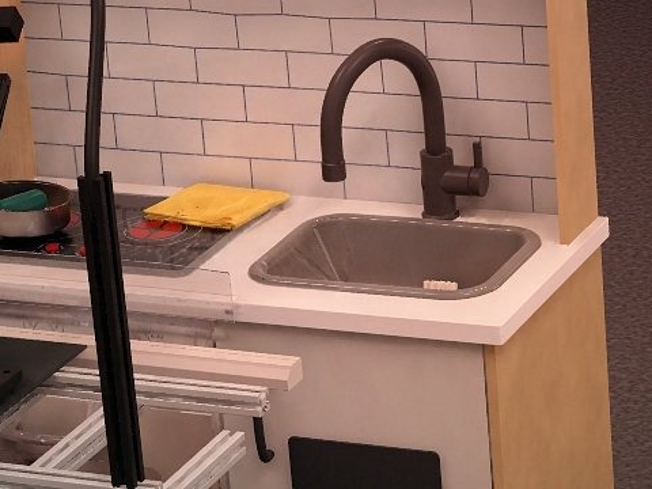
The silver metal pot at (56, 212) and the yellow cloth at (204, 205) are 0.15 m apart.
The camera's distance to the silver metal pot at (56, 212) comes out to 3.01 m.
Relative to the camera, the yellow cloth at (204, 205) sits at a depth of 3.06 m.
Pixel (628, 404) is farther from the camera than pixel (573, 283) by 1.24 m.
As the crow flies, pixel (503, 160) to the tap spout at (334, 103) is 0.20 m.
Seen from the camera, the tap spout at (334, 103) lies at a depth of 2.89 m.
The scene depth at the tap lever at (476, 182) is 2.97 m.
